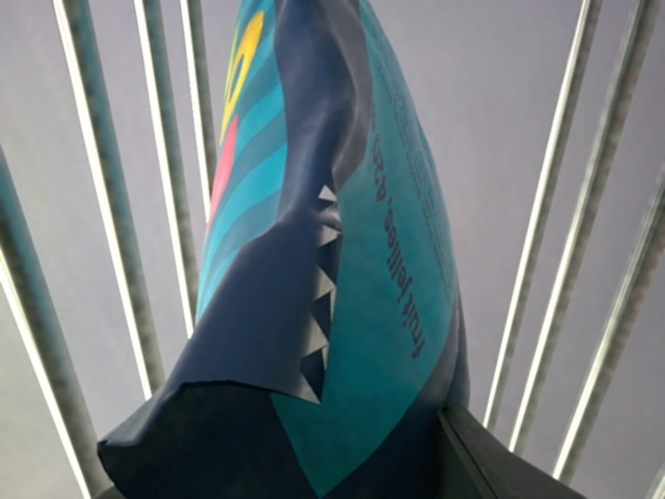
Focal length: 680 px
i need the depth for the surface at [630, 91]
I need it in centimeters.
Around 23.1 cm

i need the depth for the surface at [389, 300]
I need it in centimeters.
Around 10.7 cm

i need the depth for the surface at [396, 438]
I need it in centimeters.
Around 11.8 cm

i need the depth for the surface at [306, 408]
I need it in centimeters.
Around 9.6 cm

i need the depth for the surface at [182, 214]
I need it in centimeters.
Around 27.6 cm

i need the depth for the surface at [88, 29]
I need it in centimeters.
Around 17.3 cm

